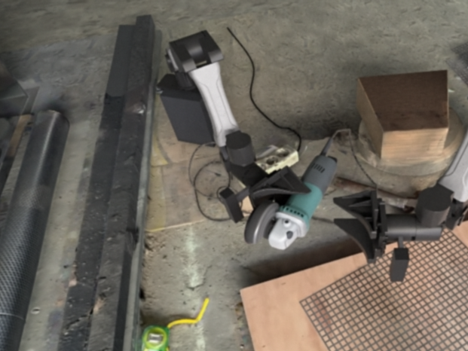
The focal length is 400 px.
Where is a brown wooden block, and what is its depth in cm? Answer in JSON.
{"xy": [429, 140], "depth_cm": 111.3}
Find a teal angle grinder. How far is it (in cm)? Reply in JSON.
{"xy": [320, 178], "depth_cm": 86.8}
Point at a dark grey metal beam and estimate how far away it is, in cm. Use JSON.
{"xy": [148, 148], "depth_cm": 132.3}
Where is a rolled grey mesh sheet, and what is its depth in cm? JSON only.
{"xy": [17, 276], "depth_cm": 99.1}
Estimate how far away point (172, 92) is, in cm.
124.4
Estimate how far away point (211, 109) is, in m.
0.91
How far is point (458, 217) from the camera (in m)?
0.79
